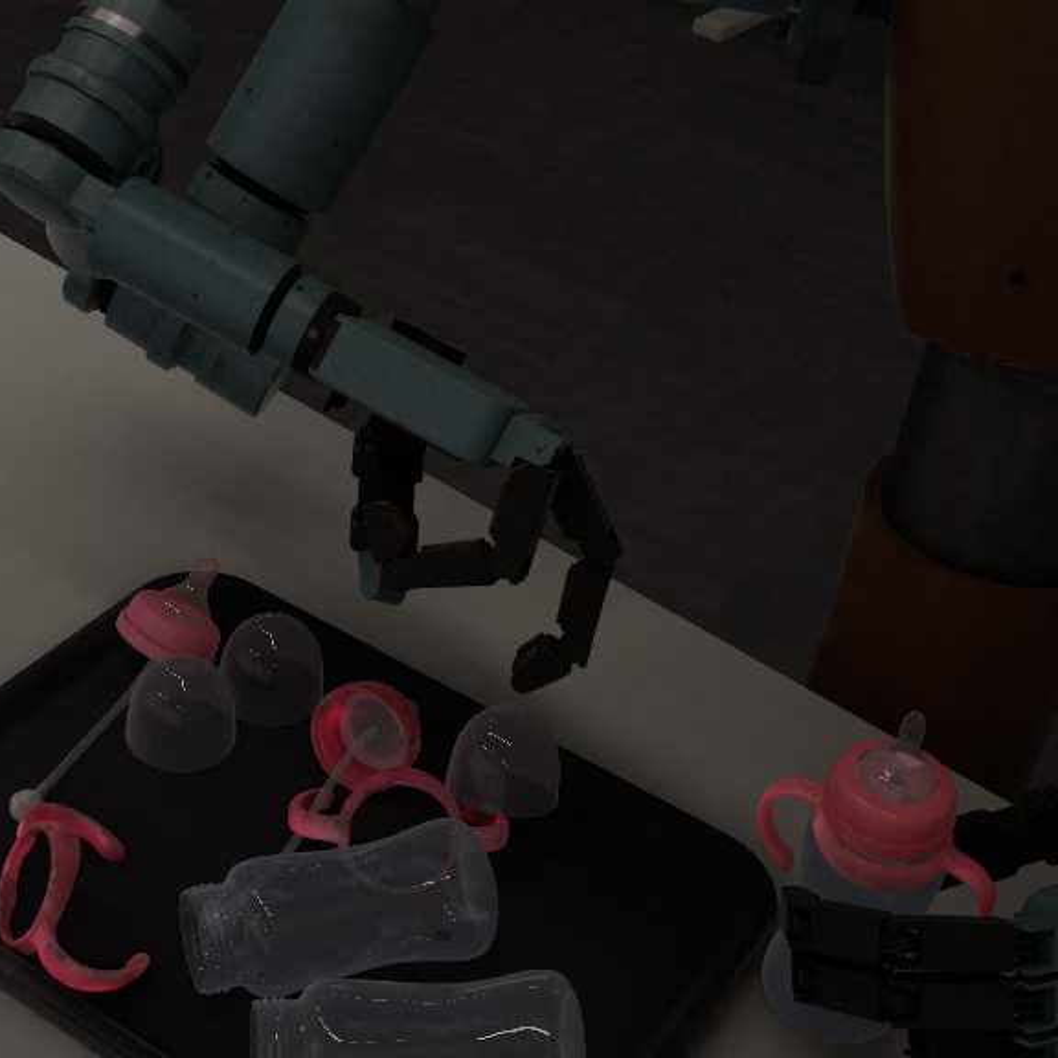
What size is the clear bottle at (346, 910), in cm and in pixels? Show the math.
Real size ≈ 15.3 cm
Edge pixels: (183, 943), (493, 881)
Size in pixels = √((493 − 183)² + (943 − 881)²) = 316 px
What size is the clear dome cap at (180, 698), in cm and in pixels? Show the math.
Real size ≈ 6.4 cm
Edge pixels: (180, 653), (180, 773)
Size in pixels = 773 − 653 = 120 px
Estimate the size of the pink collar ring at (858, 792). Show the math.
Real size ≈ 5.9 cm
Edge pixels: (862, 742), (920, 859)
Size in pixels = √((920 − 862)² + (859 − 742)²) = 131 px
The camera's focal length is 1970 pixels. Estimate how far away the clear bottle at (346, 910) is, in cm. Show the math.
Depth = focal length × real size ÷ size in pixels = 1970 × 15.3 ÷ 316 = 95.4 cm
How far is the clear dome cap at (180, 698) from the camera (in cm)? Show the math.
Depth = focal length × real size ÷ size in pixels = 1970 × 6.4 ÷ 120 = 105.1 cm
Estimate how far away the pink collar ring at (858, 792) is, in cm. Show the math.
Depth = focal length × real size ÷ size in pixels = 1970 × 5.9 ÷ 131 = 88.7 cm
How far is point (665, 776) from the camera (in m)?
1.102
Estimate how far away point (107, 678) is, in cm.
112.2
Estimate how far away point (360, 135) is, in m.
1.116
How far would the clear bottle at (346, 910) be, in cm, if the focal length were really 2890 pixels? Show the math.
Depth = focal length × real size ÷ size in pixels = 2890 × 15.3 ÷ 316 = 139.9 cm
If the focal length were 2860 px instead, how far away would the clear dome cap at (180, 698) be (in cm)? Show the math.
Depth = focal length × real size ÷ size in pixels = 2860 × 6.4 ÷ 120 = 152.5 cm
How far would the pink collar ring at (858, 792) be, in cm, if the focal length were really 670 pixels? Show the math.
Depth = focal length × real size ÷ size in pixels = 670 × 5.9 ÷ 131 = 30.2 cm
